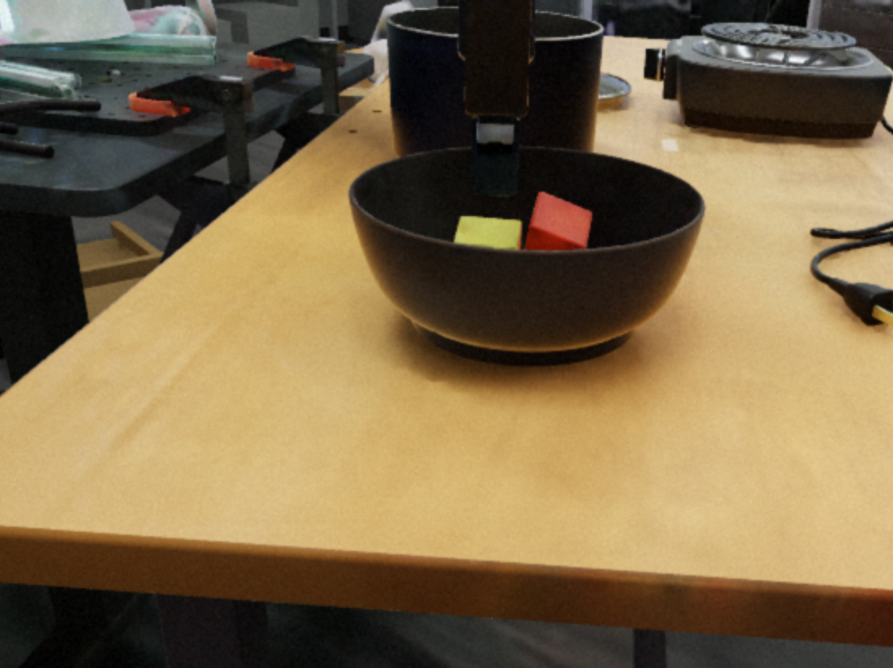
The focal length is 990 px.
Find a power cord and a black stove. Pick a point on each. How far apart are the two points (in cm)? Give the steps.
Power cord: at (859, 296), depth: about 52.0 cm
Black stove: at (809, 86), depth: about 85.1 cm
Difference across the image: about 20.5 cm
Depth difference = 85.1 - 52.0 = 33.1 cm
Distance = sqrt(difference across the image^2 + depth difference^2) = sqrt(20.5^2 + 33.1^2) = 38.9 cm
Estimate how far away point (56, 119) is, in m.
0.77
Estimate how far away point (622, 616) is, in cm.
33.2
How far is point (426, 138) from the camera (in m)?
0.72
